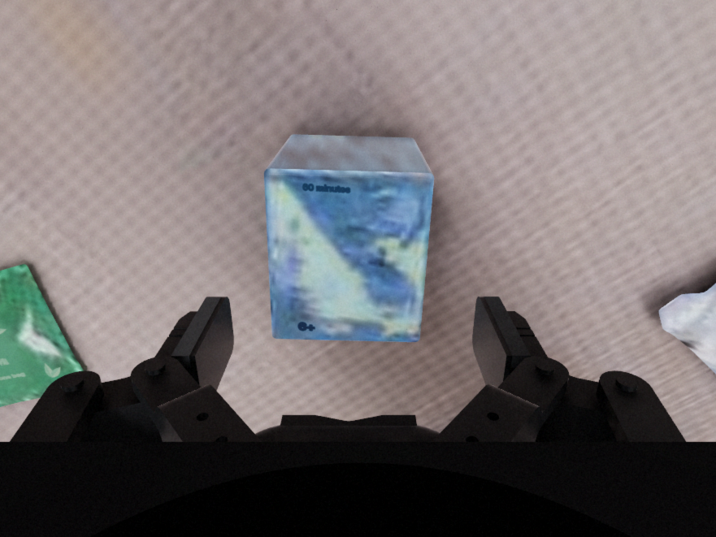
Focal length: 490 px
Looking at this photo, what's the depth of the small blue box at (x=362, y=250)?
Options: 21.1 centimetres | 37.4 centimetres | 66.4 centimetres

21.1 centimetres

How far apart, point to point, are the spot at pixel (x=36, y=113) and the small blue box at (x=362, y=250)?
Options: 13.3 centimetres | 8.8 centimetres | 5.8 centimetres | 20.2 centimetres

20.2 centimetres

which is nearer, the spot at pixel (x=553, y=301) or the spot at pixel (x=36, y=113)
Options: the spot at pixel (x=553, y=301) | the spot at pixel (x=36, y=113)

the spot at pixel (x=36, y=113)

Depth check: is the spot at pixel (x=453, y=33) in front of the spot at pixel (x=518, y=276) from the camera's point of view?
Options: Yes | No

Yes

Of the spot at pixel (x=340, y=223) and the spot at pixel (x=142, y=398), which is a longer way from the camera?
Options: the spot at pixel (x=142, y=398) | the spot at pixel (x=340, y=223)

the spot at pixel (x=340, y=223)

